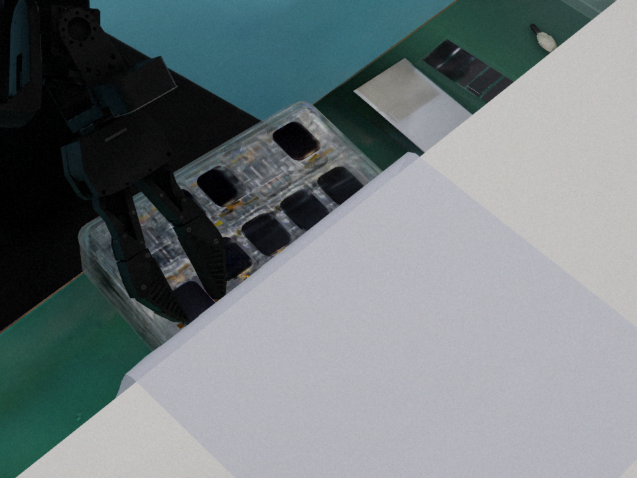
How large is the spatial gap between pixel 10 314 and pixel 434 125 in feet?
2.118

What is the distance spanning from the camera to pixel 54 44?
1067 millimetres

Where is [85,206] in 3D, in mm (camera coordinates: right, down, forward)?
(-329, -46, 1822)

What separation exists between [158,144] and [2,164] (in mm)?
654

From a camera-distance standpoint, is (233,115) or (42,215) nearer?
(42,215)

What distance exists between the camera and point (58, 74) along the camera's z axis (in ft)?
3.753

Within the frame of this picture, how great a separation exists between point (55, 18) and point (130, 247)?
0.203 meters

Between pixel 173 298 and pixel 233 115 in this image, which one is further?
pixel 233 115

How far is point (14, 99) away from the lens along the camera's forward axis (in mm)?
1055

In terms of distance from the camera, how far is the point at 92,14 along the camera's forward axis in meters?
1.080

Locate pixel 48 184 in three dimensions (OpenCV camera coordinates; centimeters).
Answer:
(-36.5, -7.3, 174.3)

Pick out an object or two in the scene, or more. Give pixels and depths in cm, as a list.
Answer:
- clear tray (245, 159): 130.6 cm
- white sheet (388, 89): 145.4 cm
- watch screen (296, 135): 132.9 cm

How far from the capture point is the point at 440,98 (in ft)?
4.767

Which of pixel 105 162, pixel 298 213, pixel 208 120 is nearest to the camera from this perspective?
pixel 105 162

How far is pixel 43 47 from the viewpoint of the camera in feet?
3.571

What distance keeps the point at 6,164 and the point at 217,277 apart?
646 millimetres

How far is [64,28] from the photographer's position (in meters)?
1.063

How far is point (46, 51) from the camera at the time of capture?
1088 mm
